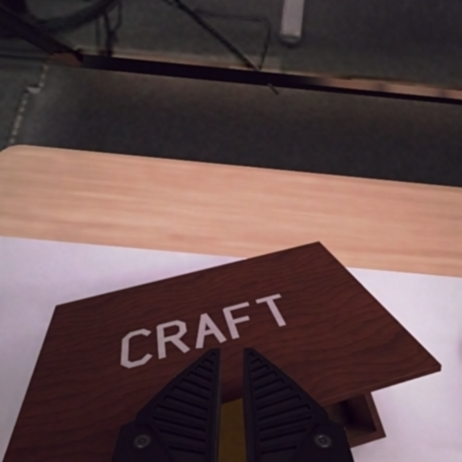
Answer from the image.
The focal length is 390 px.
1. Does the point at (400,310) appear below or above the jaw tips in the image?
Above
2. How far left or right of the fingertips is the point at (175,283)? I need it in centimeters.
Left: 3.9 centimeters
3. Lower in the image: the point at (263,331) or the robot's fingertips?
The robot's fingertips
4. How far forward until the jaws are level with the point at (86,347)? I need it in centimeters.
5.8 centimeters
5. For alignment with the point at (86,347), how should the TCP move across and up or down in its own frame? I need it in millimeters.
Left: 83 millimeters, then down: 22 millimeters
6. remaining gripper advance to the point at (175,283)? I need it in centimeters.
11.2 centimeters
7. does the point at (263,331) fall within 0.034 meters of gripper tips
No
